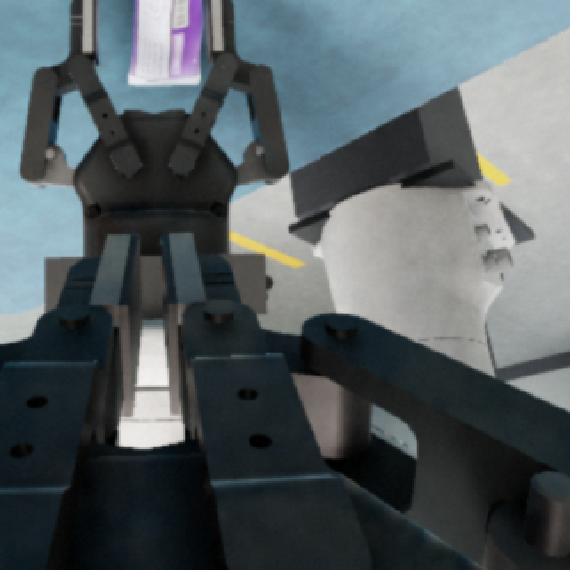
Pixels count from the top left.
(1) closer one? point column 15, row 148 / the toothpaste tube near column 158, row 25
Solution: The toothpaste tube near column 158, row 25.
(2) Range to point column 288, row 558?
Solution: ~63 mm.
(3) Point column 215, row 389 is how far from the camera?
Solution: ~89 mm.
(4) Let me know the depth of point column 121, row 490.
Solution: ~81 mm.
